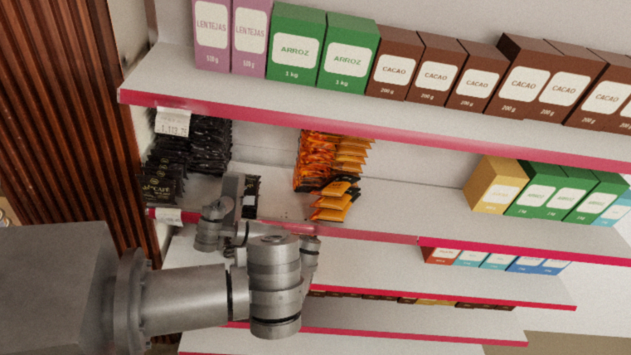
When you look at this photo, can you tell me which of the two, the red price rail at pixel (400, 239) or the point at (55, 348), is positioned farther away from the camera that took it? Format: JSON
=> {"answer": "red price rail at pixel (400, 239)"}
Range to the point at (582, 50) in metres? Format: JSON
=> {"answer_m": 1.03}
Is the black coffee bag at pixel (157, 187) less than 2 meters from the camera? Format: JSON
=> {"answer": true}
